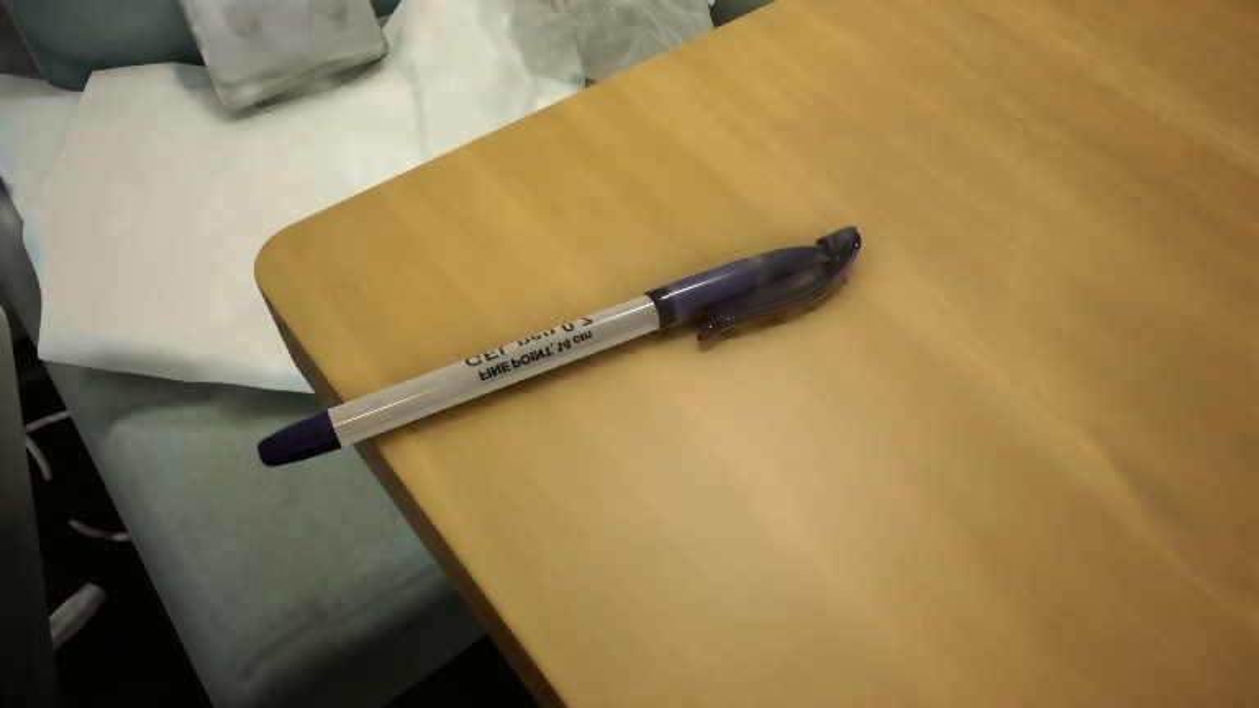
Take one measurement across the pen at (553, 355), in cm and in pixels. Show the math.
Real span ~ 14.1 cm
Opposite edges: (259, 454), (857, 255)
Span in pixels = sqrt((857 - 259)**2 + (454 - 255)**2) = 630 px
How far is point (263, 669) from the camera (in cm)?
41.9
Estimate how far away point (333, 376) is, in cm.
18.3
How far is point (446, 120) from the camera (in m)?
0.60
